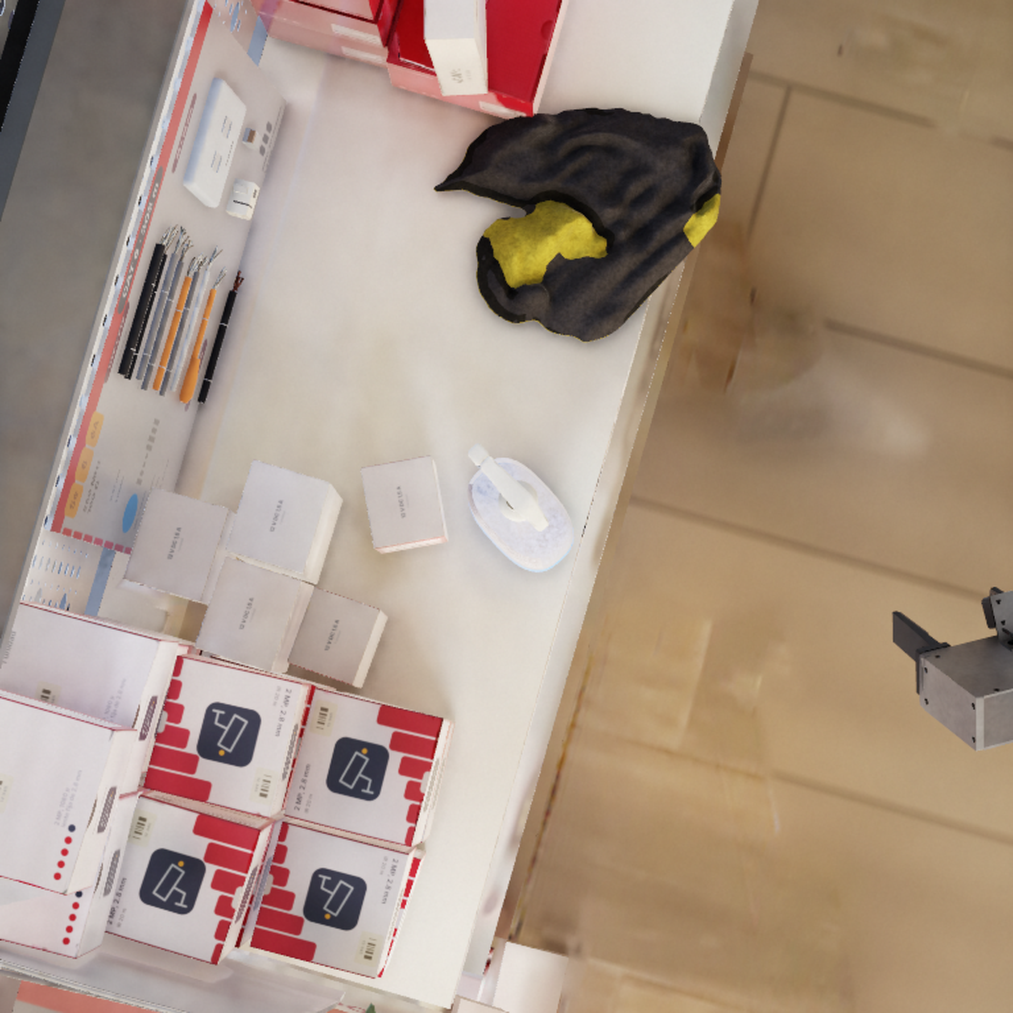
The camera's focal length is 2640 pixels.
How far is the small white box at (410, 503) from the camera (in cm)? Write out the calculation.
True size ≈ 5.9 cm
Edge pixels: (368, 511), (441, 498)
Size in the image = √((441 − 368)² + (511 − 498)²) = 74 px
Distance = focal length × true size ÷ size in the image = 2640 × 5.9 ÷ 74 = 210.5 cm
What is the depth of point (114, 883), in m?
1.877
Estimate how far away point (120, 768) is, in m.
1.782
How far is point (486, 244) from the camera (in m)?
2.185
